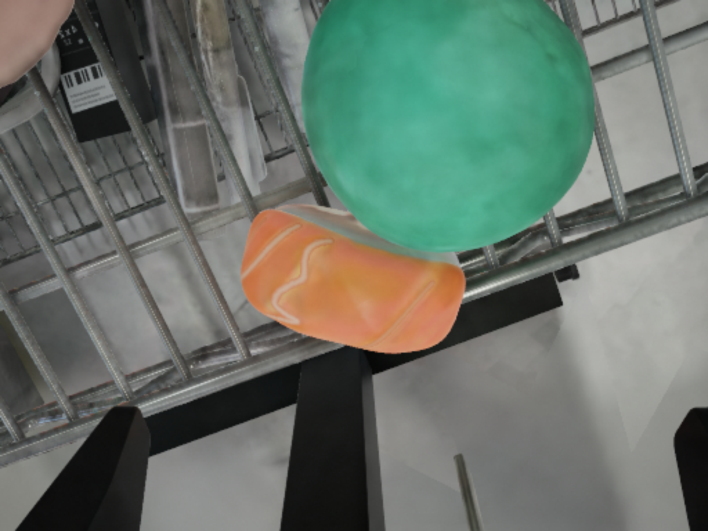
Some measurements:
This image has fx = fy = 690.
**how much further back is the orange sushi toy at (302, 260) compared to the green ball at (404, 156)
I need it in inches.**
1.5 inches

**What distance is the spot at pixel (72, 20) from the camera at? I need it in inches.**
24.5 inches

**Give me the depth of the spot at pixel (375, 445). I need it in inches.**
28.4 inches

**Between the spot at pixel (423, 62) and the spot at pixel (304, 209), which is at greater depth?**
The spot at pixel (304, 209)

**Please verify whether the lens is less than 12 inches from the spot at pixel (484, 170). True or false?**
True

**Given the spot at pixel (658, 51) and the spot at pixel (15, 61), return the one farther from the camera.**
The spot at pixel (658, 51)

